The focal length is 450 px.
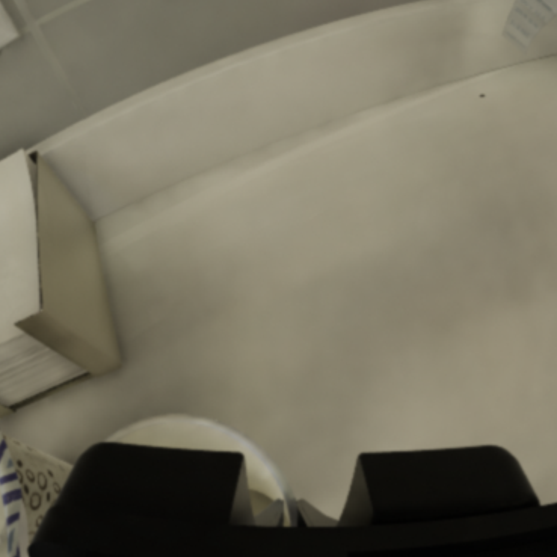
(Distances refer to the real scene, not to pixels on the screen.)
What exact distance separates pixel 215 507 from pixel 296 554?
0.010 m

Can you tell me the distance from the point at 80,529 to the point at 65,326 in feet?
0.872

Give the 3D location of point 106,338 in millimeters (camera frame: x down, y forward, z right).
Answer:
(47, 333, -136)

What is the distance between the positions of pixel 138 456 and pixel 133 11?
34.1 centimetres

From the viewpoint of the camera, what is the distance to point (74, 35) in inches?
11.12

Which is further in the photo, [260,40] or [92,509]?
[260,40]

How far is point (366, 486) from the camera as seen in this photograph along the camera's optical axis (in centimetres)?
4.3

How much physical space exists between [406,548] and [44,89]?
1.257ft

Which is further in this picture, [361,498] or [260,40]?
[260,40]

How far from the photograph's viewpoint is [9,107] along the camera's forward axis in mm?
305

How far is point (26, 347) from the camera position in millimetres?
276

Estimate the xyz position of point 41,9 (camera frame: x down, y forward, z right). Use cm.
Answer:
(-19.6, 25.4, -17.3)

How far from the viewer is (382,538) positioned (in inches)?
1.39

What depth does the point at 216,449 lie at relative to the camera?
18.1 cm

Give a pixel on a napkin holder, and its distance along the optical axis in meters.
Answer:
(68,266), 0.315 meters

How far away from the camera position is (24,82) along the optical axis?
29.4cm

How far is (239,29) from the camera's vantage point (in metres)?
0.334
